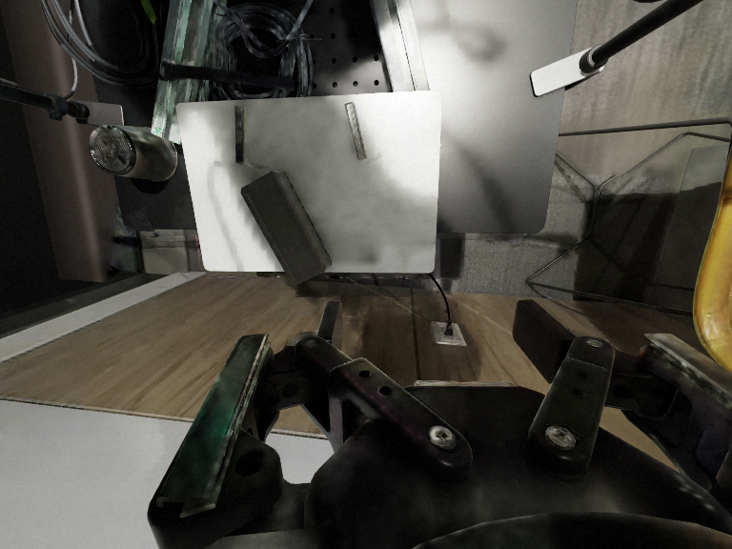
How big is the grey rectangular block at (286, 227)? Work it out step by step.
Actual size ≈ 12.5 cm
Opposite edges: (260, 177), (313, 276)
Size in the image = √((313 − 260)² + (276 − 177)²) = 112 px
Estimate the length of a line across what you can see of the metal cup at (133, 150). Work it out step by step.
Actual size ≈ 6.3 cm
Opposite edges: (129, 177), (137, 126)
Size in the image = √((137 − 129)² + (177 − 126)²) = 52 px
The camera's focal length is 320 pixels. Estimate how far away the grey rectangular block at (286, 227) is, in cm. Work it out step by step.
Distance = focal length × actual size ÷ size in the image = 320 × 12.5 ÷ 112 = 35.7 cm
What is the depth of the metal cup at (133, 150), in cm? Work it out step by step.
Distance = focal length × actual size ÷ size in the image = 320 × 6.3 ÷ 52 = 38.8 cm
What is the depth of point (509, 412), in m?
0.084
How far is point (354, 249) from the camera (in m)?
0.391
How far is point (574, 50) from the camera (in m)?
1.097
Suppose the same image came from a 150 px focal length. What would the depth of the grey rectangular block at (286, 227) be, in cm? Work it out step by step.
Distance = focal length × actual size ÷ size in the image = 150 × 12.5 ÷ 112 = 16.7 cm
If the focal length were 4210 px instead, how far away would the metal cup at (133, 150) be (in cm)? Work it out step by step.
Distance = focal length × actual size ÷ size in the image = 4210 × 6.3 ÷ 52 = 510.1 cm
